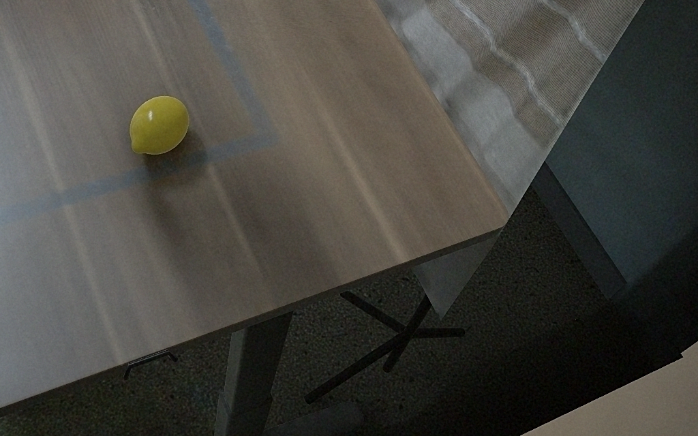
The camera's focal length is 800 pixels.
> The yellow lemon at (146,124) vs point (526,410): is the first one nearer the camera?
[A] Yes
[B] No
[A]
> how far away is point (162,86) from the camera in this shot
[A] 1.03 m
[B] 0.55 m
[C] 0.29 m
[A]
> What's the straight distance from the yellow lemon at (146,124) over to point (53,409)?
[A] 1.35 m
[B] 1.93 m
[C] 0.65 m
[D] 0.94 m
[D]
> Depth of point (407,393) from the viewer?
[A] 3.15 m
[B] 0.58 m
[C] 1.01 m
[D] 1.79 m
[D]
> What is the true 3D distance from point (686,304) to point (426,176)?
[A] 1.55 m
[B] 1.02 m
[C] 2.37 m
[B]
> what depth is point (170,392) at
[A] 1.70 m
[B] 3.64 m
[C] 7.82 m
[A]
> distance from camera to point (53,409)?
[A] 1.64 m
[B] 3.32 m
[A]
